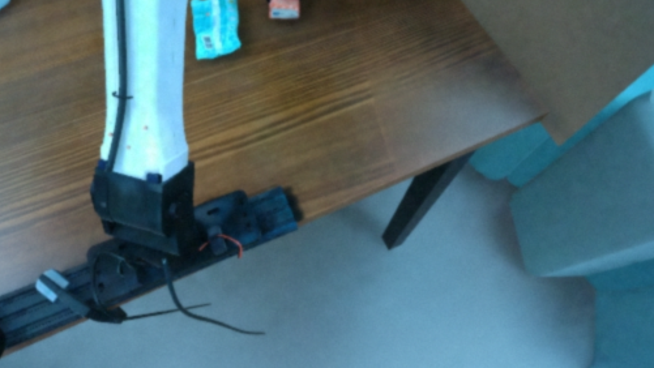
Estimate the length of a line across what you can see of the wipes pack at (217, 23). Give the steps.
Actual span ~ 7.5 cm
Edge pixels: (193, 26), (238, 21)
Span in pixels = sqrt((238 - 193)**2 + (26 - 21)**2) = 45 px
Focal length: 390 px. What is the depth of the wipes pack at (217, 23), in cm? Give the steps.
Distance = focal length * actual span / span in pixels = 390 * 7.5 / 45 = 65.0 cm
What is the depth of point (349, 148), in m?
0.561
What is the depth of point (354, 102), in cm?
59.3
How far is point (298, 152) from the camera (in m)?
0.560
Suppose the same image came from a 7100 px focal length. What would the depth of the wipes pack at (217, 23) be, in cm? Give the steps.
Distance = focal length * actual span / span in pixels = 7100 * 7.5 / 45 = 1183.3 cm
